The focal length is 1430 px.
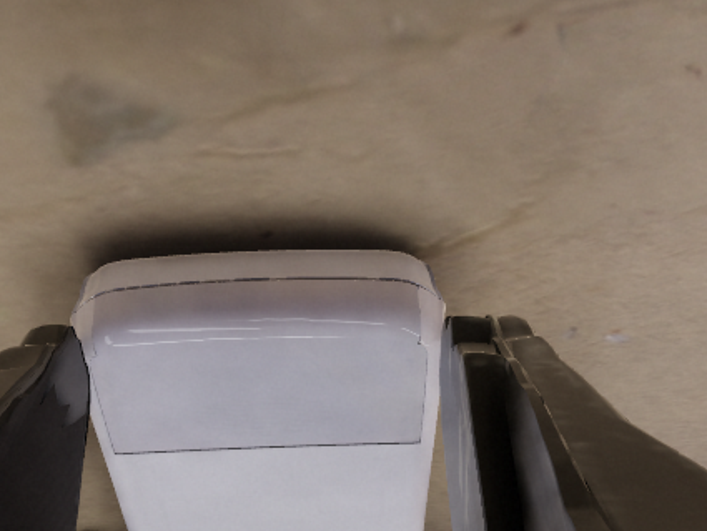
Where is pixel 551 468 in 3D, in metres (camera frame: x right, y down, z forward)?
(0.014, 0.014, 0.100)

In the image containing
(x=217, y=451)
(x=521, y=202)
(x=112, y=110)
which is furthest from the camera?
(x=217, y=451)

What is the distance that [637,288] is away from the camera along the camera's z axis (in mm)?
226

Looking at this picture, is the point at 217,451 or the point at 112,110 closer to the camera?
the point at 112,110

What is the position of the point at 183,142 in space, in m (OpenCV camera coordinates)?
(-0.023, -0.016, 0.190)

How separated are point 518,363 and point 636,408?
0.141 metres

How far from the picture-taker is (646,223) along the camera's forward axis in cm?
21.1

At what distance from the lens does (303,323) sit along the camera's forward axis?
19.9 cm

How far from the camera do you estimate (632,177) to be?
20.2 cm

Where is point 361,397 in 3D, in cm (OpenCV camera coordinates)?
(0.1, 2.0, 21.4)

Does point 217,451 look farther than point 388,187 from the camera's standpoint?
Yes

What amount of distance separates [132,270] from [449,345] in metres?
0.075

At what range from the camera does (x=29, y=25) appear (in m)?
0.170

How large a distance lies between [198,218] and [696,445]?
11.9cm

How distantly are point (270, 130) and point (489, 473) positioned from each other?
0.080m

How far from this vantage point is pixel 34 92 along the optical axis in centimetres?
18.0

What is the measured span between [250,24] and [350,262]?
0.045 metres

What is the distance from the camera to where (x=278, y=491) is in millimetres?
241

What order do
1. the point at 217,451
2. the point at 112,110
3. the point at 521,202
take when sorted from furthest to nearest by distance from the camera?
the point at 217,451 > the point at 521,202 > the point at 112,110

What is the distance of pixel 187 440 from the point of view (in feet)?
0.732

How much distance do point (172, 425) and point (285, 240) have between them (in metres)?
0.034

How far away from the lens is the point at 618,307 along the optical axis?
9.08 inches
